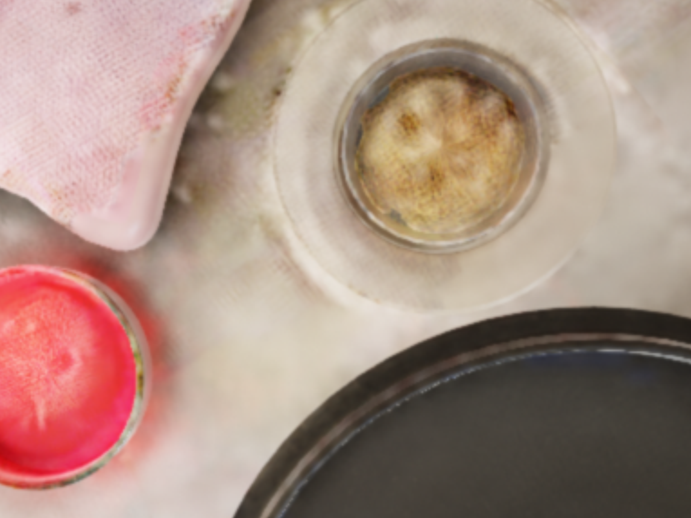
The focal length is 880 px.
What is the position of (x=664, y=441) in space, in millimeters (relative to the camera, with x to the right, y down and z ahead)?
(41, 24, 120)

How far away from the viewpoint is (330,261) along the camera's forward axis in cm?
22.4

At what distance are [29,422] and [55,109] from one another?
8.1 cm

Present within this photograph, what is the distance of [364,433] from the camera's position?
0.117 m

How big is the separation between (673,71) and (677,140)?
0.052ft

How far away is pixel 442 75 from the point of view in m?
0.230

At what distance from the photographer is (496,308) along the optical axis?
22.5 centimetres

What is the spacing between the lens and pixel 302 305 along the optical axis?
225 millimetres

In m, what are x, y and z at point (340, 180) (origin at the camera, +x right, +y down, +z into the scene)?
(-0.002, -0.021, 0.241)

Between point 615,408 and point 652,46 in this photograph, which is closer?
point 615,408

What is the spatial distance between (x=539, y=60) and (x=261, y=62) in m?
0.068

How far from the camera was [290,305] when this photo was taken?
0.225m

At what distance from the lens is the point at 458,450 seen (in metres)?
0.119

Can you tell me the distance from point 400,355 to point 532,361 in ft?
0.055

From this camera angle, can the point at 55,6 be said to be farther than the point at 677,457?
Yes

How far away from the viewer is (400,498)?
120mm

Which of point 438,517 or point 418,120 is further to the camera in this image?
point 418,120
